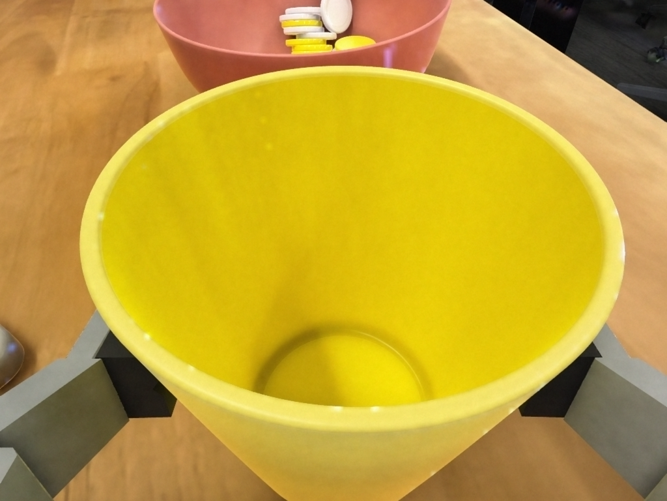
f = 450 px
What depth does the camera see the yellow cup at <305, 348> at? Approx. 0.139 metres.
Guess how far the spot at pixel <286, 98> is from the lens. Approx. 0.095 metres.
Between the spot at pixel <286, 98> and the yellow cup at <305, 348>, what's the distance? Approx. 0.077 metres.
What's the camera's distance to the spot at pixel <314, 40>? Approx. 0.312 metres.
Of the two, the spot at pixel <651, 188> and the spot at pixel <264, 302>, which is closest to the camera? The spot at pixel <264, 302>.
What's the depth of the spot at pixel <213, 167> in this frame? Approx. 0.093 metres.
